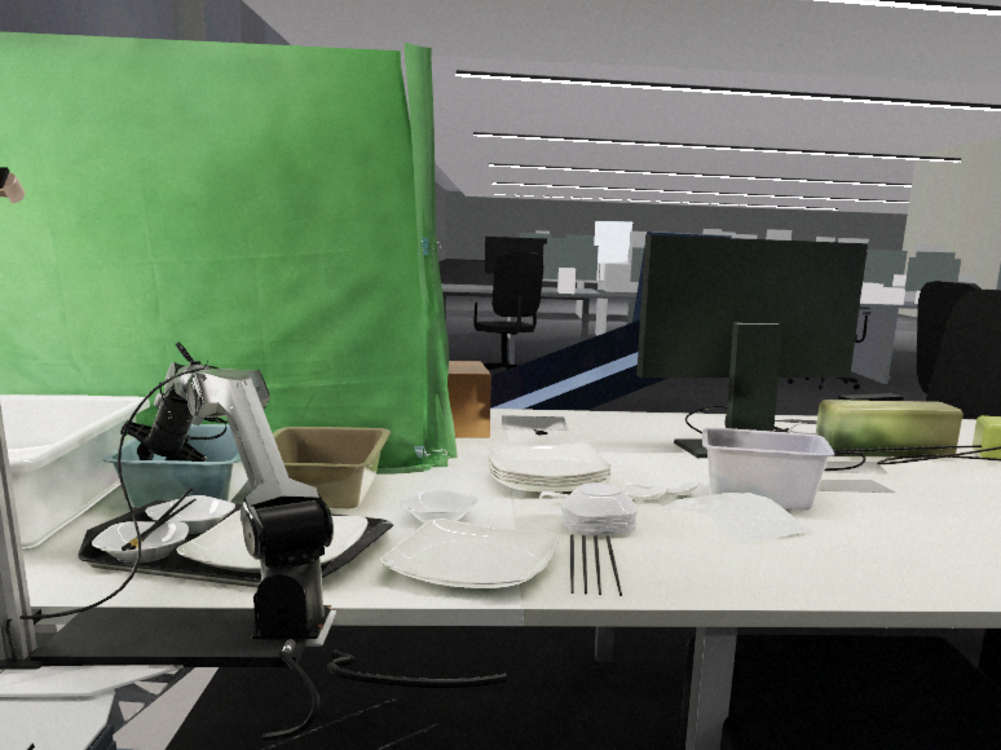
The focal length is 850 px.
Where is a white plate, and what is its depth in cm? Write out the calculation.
Pixel: (527, 463)
Edge pixels: (491, 461), (604, 459)
Apparent size = √((604 − 491)² + (461 − 459)²) = 113 px
Real size ≈ 23.8 cm
Distance from the camera = focal length × real size ÷ apparent size = 850 × 23.8 ÷ 113 = 179.0 cm
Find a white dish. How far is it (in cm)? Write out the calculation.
Pixel: (591, 498)
Edge pixels: (562, 499), (631, 499)
Apparent size = 631 − 562 = 69 px
Real size ≈ 12.0 cm
Distance from the camera = focal length × real size ÷ apparent size = 850 × 12.0 ÷ 69 = 147.8 cm
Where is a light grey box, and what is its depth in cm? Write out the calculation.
Pixel: (779, 455)
Edge pixels: (708, 465), (823, 473)
Apparent size = √((823 − 708)² + (473 − 465)²) = 115 px
Real size ≈ 21.4 cm
Distance from the camera = focal length × real size ÷ apparent size = 850 × 21.4 ÷ 115 = 158.2 cm
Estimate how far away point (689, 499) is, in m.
1.63
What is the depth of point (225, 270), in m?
1.69
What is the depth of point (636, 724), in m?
2.26
